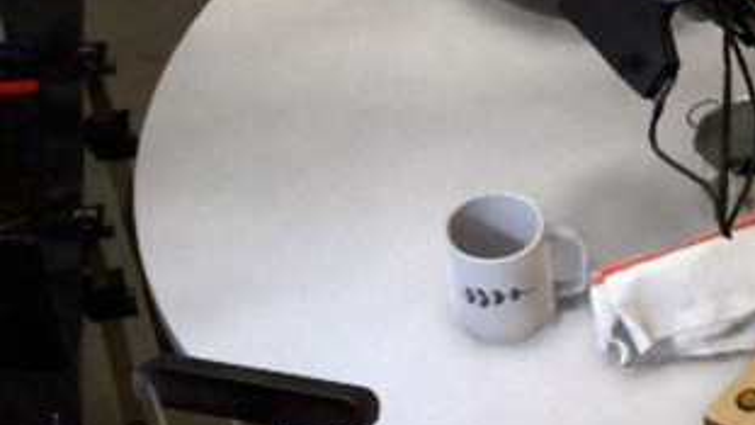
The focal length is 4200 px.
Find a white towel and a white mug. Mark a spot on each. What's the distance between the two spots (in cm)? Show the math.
White towel: pixel (710, 299), depth ≈ 334.5 cm
White mug: pixel (508, 282), depth ≈ 334.8 cm
Difference across the image ≈ 16.1 cm
Depth difference = 334.8 − 334.5 = 0.3 cm
Straight-line distance = √(difference across the image² + depth difference²) = √(16.1² + 0.3²) = 16.1 cm
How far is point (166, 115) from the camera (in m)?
3.62
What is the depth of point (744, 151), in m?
3.53
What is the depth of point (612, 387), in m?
3.35
